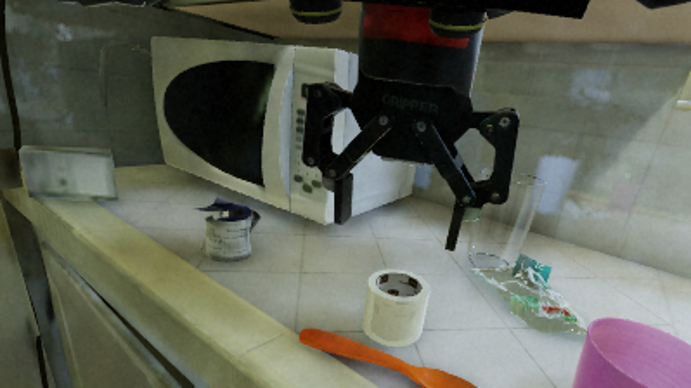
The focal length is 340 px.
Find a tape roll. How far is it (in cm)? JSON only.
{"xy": [392, 309], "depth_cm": 28.6}
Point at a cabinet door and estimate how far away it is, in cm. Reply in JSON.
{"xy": [115, 383], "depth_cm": 48.8}
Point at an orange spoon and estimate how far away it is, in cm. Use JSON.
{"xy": [331, 342], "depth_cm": 28.2}
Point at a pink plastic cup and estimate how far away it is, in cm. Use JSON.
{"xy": [638, 371], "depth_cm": 23.5}
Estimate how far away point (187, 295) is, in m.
0.318
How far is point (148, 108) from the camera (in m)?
0.710
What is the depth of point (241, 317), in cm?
30.5
